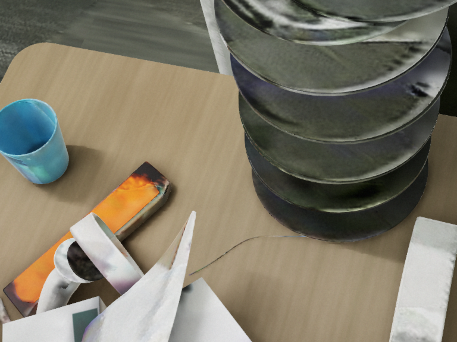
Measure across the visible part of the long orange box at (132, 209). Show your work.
Real size ≈ 5.2 cm
Edges: (114, 189), (143, 221)
Apparent size = √((143 − 114)² + (221 − 189)²) = 43 px
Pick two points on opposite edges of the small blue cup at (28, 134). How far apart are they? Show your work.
Real size ≈ 10.3 cm
Edges: (18, 100), (43, 184)
Apparent size = √((43 − 18)² + (184 − 100)²) = 88 px
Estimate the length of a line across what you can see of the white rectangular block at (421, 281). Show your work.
Real size ≈ 4.8 cm
Edges: (401, 278), (450, 287)
Apparent size = √((450 − 401)² + (287 − 278)²) = 50 px
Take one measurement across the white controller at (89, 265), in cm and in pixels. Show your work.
Real size ≈ 11.3 cm
Edges: (37, 305), (120, 243)
Apparent size = √((120 − 37)² + (305 − 243)²) = 104 px
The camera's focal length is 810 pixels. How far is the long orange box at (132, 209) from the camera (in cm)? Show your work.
Depth = focal length × real size ÷ apparent size = 810 × 5.2 ÷ 43 = 98.0 cm
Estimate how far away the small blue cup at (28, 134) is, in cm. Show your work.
Depth = focal length × real size ÷ apparent size = 810 × 10.3 ÷ 88 = 94.8 cm
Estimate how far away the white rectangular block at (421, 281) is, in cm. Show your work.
Depth = focal length × real size ÷ apparent size = 810 × 4.8 ÷ 50 = 77.8 cm
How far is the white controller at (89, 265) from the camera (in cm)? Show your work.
Depth = focal length × real size ÷ apparent size = 810 × 11.3 ÷ 104 = 88.0 cm
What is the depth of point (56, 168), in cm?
94.5
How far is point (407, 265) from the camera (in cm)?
81.3
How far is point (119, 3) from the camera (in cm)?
206.5
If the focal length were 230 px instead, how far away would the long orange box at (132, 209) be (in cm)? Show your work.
Depth = focal length × real size ÷ apparent size = 230 × 5.2 ÷ 43 = 27.8 cm
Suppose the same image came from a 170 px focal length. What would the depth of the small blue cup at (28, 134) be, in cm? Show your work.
Depth = focal length × real size ÷ apparent size = 170 × 10.3 ÷ 88 = 19.9 cm
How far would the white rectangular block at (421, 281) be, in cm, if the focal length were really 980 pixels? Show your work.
Depth = focal length × real size ÷ apparent size = 980 × 4.8 ÷ 50 = 94.1 cm
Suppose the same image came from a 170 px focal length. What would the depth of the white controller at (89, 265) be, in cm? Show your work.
Depth = focal length × real size ÷ apparent size = 170 × 11.3 ÷ 104 = 18.5 cm
